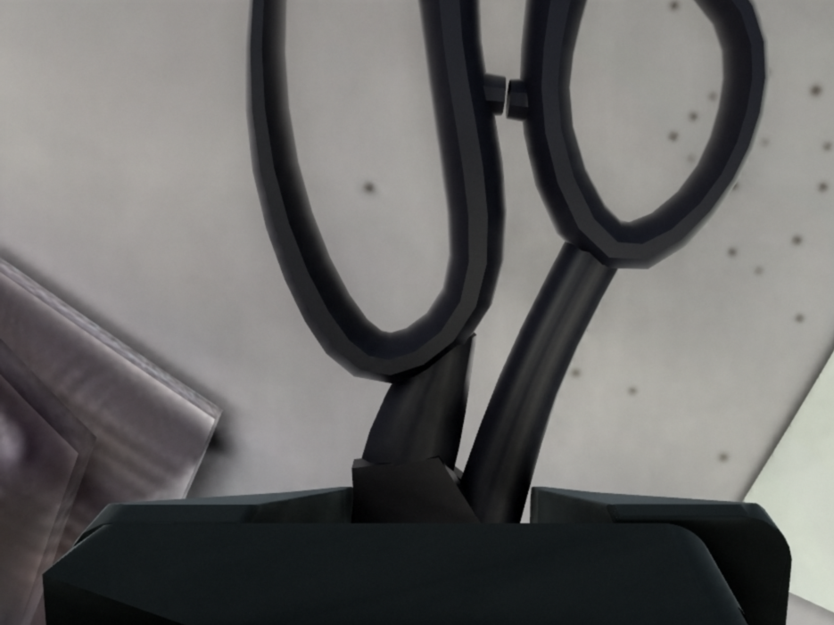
Query: Quick sanity check: is the surface at 582,481 closer than 4 centimeters to the end effector tips?
Result: No
Query: Estimate how far the surface at 37,37 sits to the left or right of the gripper tips. (Unit: centimetres) Round it.
Result: Seen from the wrist camera, the surface at 37,37 is offset from the fingertips by 9 centimeters to the left.
Query: camera to the surface at 665,495 distance pls
(Unit: centimetres) Round it.
Result: Relative to the camera, the surface at 665,495 sits at a depth of 24 centimeters.
Query: Please report the left/right offset of the surface at 665,495 from the gripper. (Unit: centimetres) Round it.
Result: Seen from the wrist camera, the surface at 665,495 is offset from the fingertips by 6 centimeters to the right.
Query: How far does the TCP still need to travel forward to reach the level of the surface at 37,37? (Unit: centimetres) Round it.
Result: Along where the gripper points, the separation between its tips and the surface at 37,37 is 6 centimeters.
Query: In the hand cam, gripper up or down to aim squarely at the surface at 37,37?
Result: For the jaws to point directly at the surface at 37,37, the camera frame direction is up.
